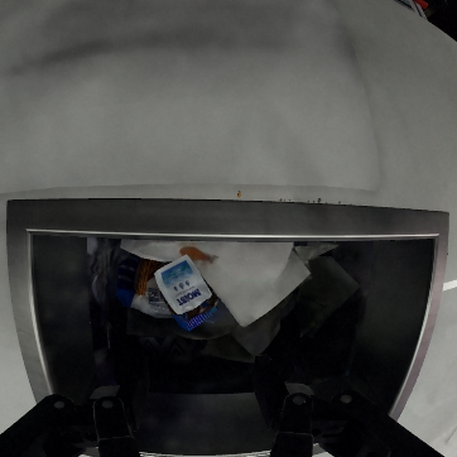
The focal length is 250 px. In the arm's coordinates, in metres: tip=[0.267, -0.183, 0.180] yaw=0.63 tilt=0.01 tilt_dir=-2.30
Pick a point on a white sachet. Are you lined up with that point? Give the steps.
White sachet: at (169, 279)
Going straight down, the gripper lands at: (198, 295)
Gap right in the image ~ -0.031 m
Gap up in the image ~ 0.018 m
Image right, in the arm's axes = (cos(yaw), sin(yaw)) = (cos(0.63), sin(0.63)) = (0.808, 0.589)
Image up, in the arm's axes = (-sin(yaw), cos(yaw)) = (-0.589, 0.808)
Move = gap right * image right + gap up * image up = -0.031 * (0.808, 0.589) + 0.018 * (-0.589, 0.808) = (-0.036, -0.004) m
New position = tip + move = (0.267, -0.183) + (-0.036, -0.004) = (0.231, -0.187) m
Distance to move = sqrt((-0.036)**2 + (-0.004)**2) = 0.036 m
Lined up (within 0.02 m)? 0.036 >= 0.02, so no
